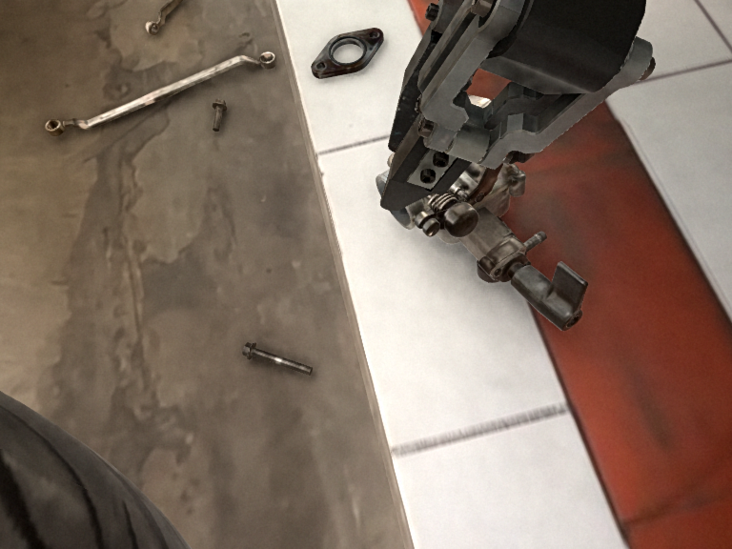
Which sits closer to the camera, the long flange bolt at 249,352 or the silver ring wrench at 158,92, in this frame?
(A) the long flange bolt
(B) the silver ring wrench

A

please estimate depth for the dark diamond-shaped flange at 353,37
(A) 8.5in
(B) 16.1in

B

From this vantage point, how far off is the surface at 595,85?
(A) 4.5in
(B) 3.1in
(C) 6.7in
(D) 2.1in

A

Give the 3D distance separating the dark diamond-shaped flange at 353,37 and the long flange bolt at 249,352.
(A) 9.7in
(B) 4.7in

A

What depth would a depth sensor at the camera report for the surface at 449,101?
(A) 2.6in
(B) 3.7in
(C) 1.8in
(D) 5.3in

D

